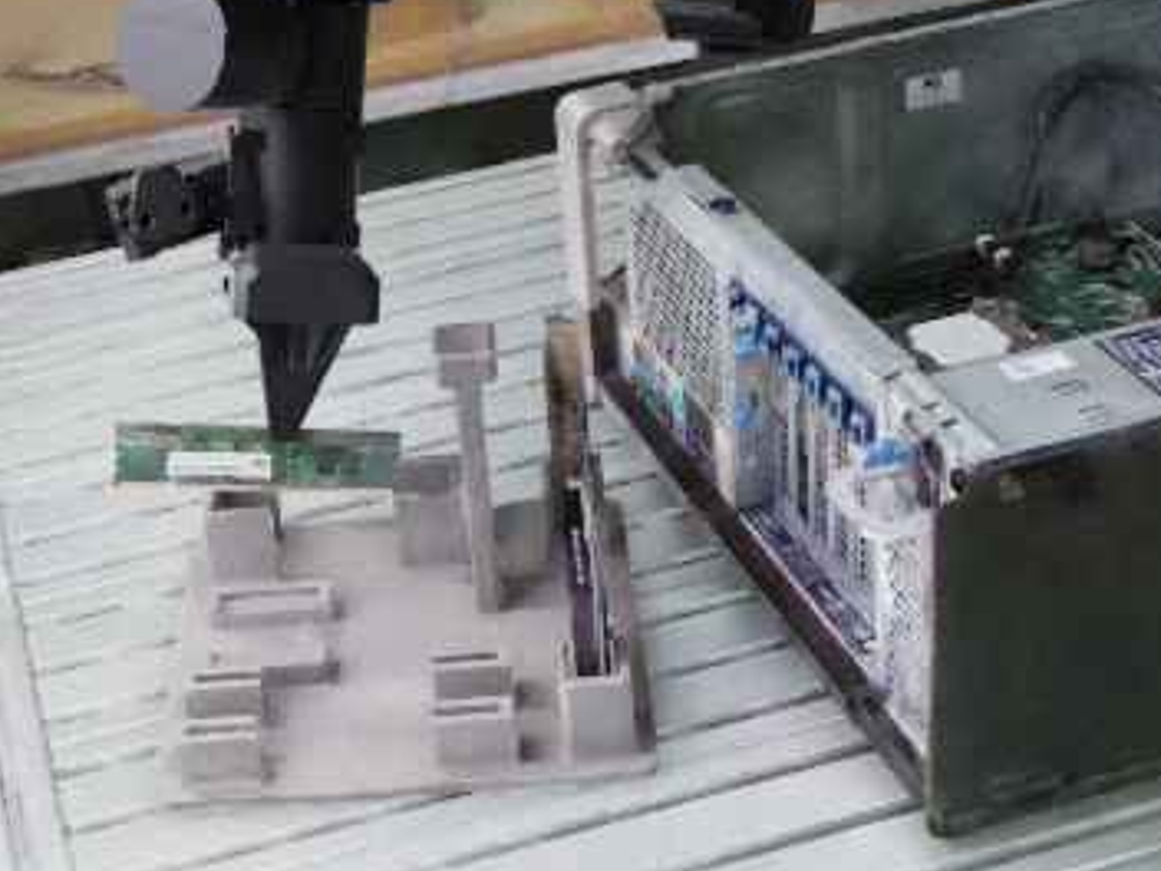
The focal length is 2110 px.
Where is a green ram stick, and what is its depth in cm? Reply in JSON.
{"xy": [278, 463], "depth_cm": 98.5}
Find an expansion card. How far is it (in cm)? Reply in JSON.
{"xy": [568, 420], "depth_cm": 99.2}
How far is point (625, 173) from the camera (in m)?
1.048
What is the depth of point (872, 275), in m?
1.200
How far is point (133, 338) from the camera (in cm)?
130.5
